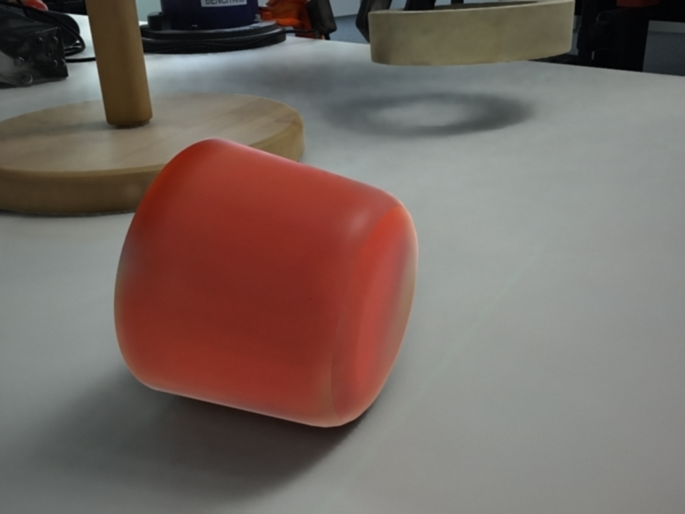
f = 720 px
**Could you estimate how far the spot at pixel <530, 256> is from the camera?**
230 mm

**Give an estimate of the distance between the red orange cup @ <249, 262> and the roll tape @ <418, 40>.**
270 mm

**Determine whether the roll tape @ <418, 40> or the red orange cup @ <249, 262> is closer to the camera.**
the red orange cup

**Check which of the spot at pixel <129, 41> and the spot at pixel <35, 305> is farther from the camera.**
the spot at pixel <129, 41>

